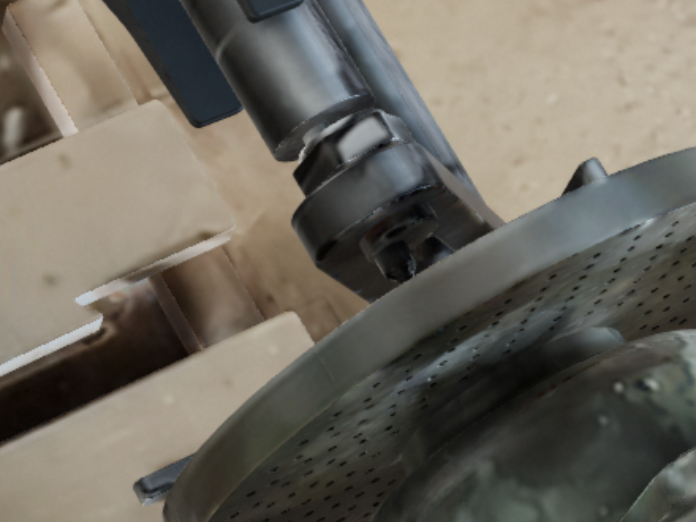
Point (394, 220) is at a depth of 0.63 m.
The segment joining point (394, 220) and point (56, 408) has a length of 1.30 m.
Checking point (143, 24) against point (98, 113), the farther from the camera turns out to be point (98, 113).
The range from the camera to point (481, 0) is 2.11 m.
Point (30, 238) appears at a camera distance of 1.91 m.
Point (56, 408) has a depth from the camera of 1.92 m.
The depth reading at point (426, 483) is 0.64 m.
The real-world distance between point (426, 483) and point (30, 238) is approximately 1.29 m.
